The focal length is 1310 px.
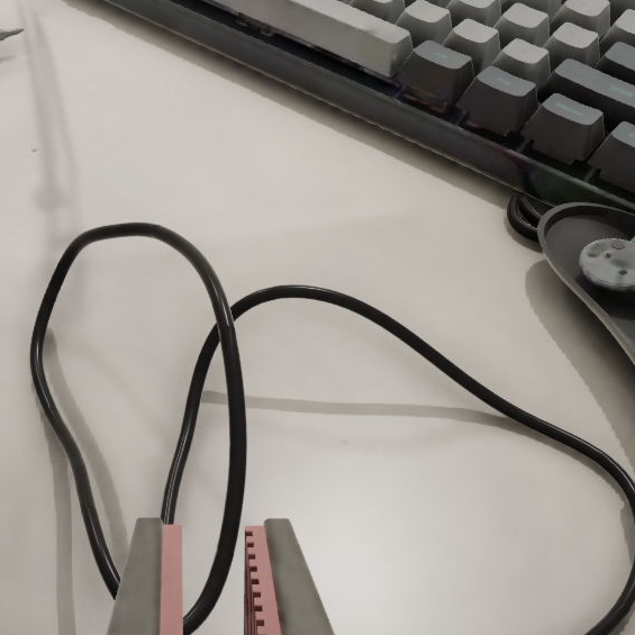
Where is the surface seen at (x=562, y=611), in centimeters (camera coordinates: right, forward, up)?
(6.0, 33.3, -7.2)

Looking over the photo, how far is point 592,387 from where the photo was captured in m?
0.391

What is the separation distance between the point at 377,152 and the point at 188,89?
7.3cm

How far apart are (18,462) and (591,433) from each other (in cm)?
15.9

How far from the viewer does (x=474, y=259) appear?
425mm

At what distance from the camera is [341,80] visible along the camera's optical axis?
18.23 inches

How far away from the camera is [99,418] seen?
0.356m

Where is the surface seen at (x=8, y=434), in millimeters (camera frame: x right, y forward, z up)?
(-83, 347, -32)

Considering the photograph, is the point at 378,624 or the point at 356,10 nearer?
the point at 378,624

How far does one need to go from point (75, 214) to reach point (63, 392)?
0.254 feet

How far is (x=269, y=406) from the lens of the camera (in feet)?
1.207

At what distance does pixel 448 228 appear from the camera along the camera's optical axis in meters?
0.435

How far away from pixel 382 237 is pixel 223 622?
0.507ft

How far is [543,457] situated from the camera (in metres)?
0.369

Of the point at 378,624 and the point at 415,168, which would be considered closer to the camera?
the point at 378,624

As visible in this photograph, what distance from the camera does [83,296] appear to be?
38.9cm
